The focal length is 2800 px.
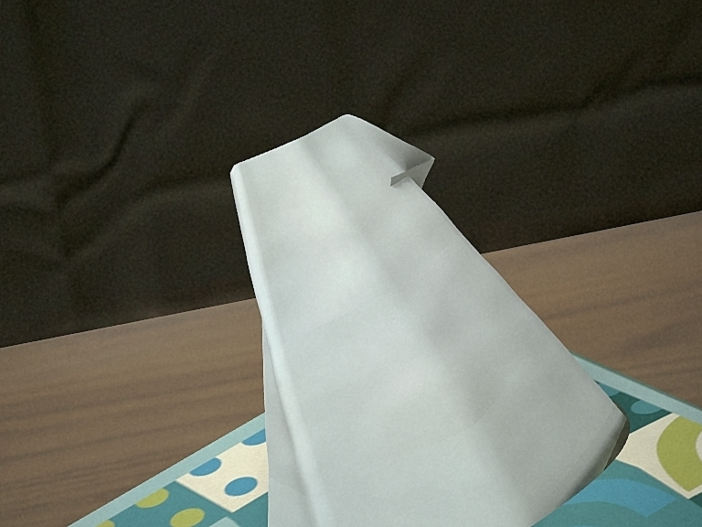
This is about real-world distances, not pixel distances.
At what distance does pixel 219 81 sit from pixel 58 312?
11.0 centimetres

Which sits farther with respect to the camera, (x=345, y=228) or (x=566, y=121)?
(x=566, y=121)

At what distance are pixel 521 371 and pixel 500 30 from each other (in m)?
0.501

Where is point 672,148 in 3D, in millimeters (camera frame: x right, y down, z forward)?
(123, -44, 1075)

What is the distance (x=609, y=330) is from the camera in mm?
1008

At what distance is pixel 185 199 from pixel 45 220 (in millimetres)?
53

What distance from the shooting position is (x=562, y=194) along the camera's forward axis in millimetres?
1077

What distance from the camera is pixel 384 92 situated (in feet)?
3.413

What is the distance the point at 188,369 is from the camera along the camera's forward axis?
102.4cm

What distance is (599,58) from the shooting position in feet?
3.434

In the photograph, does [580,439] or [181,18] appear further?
[181,18]

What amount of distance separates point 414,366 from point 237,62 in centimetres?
50.7

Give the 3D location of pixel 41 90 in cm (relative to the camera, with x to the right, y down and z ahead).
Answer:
(-11.1, -6.2, 101.0)

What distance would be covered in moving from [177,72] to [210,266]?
0.083 metres

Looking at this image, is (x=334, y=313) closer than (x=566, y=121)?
Yes

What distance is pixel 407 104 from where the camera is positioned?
1.045m

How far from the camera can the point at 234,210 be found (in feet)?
3.466

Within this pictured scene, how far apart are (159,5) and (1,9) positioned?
58mm

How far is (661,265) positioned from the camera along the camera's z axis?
41.08 inches

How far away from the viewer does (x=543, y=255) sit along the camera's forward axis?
1.062 meters

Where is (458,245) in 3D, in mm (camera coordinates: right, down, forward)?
(21, -3, 546)
